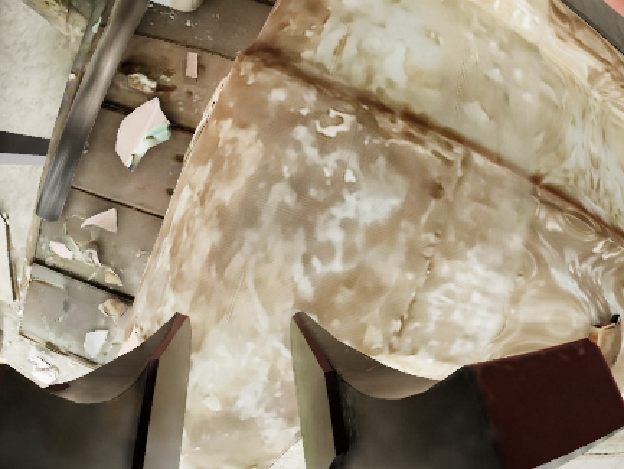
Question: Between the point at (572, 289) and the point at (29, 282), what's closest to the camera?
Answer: The closer one is the point at (572, 289).

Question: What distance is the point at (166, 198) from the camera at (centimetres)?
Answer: 38.0 cm.

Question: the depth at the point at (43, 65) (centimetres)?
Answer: Close to 95.3 cm.

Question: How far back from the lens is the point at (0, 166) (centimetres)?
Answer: It's about 98.1 cm away.

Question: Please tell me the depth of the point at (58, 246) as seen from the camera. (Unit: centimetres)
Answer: Maybe 36.0 cm.

